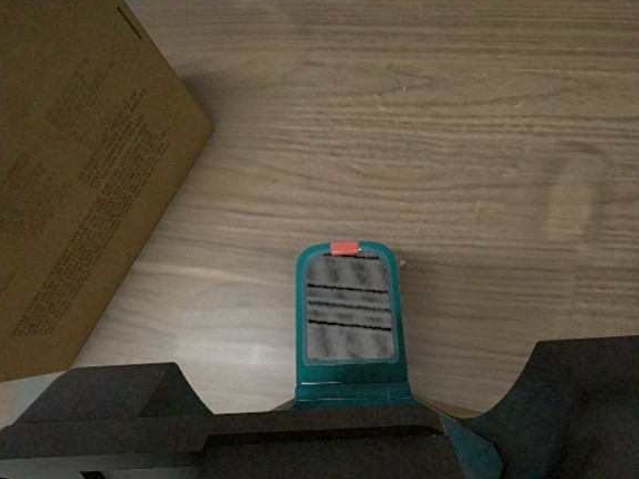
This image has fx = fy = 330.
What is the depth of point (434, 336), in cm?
22.0
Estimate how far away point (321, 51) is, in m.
0.253
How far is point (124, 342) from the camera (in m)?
0.232
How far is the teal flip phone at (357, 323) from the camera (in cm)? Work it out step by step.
True size ~ 5.0 cm
Opposite edges: (295, 326), (403, 321)
Apparent size = sqrt((403 - 295)**2 + (326 - 321)**2) = 108 px
Distance = focal length * true size / apparent size = 330 * 5.0 / 108 = 15.3 cm
